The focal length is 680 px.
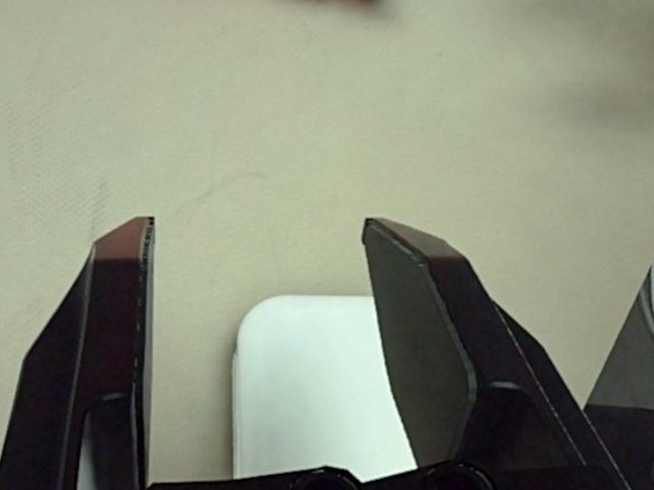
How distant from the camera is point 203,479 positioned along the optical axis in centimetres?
21.5

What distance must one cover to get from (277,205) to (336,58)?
0.09 m

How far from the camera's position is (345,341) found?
0.22m

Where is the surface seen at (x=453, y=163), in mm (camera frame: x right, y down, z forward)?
(54, -36, 307)

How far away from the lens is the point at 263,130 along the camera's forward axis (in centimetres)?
29.7

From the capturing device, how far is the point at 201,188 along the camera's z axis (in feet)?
0.90

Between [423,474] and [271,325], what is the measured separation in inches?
6.66

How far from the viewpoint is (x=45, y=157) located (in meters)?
0.27

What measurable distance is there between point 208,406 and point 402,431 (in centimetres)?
6.6

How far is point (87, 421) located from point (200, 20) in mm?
287

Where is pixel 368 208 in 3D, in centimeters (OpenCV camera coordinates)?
(1.7, -1.5, 28.5)

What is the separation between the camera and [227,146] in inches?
11.37

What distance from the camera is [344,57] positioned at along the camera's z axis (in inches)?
13.01

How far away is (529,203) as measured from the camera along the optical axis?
0.30 metres

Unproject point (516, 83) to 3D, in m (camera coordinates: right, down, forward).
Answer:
(0.090, -0.078, 0.341)

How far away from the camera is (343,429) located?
0.20m

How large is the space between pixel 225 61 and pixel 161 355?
0.488 feet
